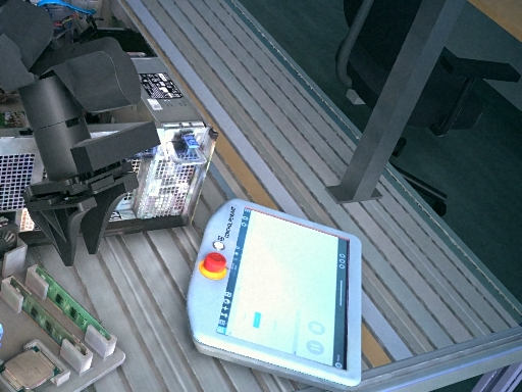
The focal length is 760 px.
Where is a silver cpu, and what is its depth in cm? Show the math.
Location: (30, 378)
Endpoints: (9, 382), (47, 358)
Span in the image = sqrt((47 - 9)**2 + (382 - 358)**2) = 45 px
Real span ~ 5.0 cm
Distance = focal length * real span / span in the image = 760 * 5.0 / 45 = 84.4 cm
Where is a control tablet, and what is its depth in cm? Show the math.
Location: (298, 270)
Endpoints: (193, 268), (360, 316)
Span in the image = sqrt((360 - 193)**2 + (316 - 268)**2) = 174 px
Real span ~ 23.1 cm
Distance = focal length * real span / span in the image = 760 * 23.1 / 174 = 100.9 cm
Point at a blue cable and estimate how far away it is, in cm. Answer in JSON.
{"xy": [43, 1], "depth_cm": 117.8}
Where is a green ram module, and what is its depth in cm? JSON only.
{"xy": [81, 322], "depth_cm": 89.4}
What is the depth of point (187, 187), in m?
1.069
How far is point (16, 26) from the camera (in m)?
0.737
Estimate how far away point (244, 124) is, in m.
1.383
